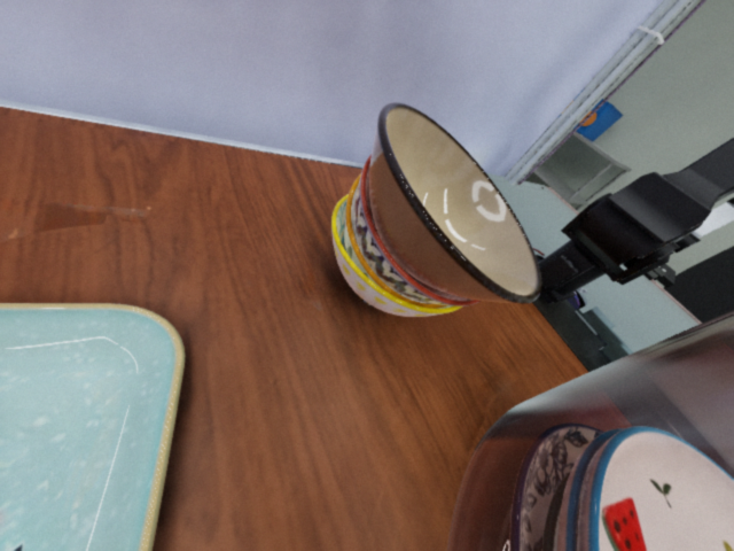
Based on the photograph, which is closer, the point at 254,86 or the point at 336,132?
the point at 254,86

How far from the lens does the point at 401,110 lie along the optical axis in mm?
139

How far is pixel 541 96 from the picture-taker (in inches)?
18.64

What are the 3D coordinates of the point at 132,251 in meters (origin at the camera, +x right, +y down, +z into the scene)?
(-0.153, -0.015, 0.163)

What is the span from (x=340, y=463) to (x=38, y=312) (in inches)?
6.31

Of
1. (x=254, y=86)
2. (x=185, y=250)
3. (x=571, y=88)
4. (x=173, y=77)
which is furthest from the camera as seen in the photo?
(x=571, y=88)

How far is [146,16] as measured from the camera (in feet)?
0.72

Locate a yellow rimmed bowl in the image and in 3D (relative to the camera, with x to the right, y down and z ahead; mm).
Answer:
(375, 294), at (5, 12, 152)

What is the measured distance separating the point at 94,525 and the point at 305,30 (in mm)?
395

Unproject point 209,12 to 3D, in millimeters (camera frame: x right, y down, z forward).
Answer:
(-146, -243, 231)

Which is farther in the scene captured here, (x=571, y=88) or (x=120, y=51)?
(x=571, y=88)

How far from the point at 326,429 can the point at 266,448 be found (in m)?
0.03

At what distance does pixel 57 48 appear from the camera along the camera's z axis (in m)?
0.21

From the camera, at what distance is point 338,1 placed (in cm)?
25.9

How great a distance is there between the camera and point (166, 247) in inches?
6.84

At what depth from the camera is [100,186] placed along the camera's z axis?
0.18 m

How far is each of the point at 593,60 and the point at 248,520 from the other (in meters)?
0.76

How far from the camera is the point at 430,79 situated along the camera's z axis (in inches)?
14.29
